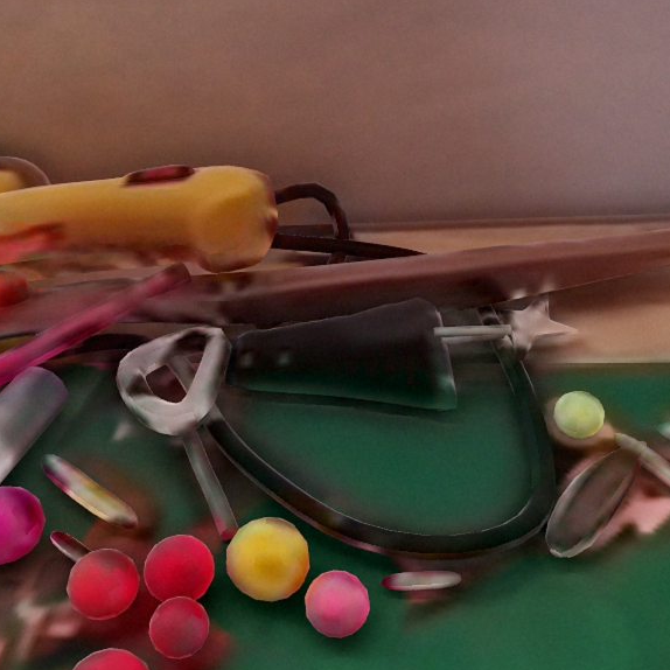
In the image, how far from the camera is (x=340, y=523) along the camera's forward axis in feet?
0.371

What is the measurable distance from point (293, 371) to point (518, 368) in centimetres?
4.6

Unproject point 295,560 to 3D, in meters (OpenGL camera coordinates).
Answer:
(-0.006, -0.032, -0.104)

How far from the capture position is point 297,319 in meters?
0.161

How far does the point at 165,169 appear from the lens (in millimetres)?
176

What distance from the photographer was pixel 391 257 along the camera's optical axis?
0.186m

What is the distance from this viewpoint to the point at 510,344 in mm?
159

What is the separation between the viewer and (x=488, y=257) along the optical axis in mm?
177

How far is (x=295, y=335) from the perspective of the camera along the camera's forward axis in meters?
0.155

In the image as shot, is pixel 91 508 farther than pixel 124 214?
No

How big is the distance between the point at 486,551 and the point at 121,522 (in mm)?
59

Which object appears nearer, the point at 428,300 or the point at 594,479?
the point at 594,479

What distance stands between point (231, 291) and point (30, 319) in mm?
43

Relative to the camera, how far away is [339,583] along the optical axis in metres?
0.101

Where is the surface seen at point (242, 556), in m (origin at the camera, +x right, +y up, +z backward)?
(-0.013, -0.032, -0.104)

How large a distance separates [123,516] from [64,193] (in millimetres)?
87
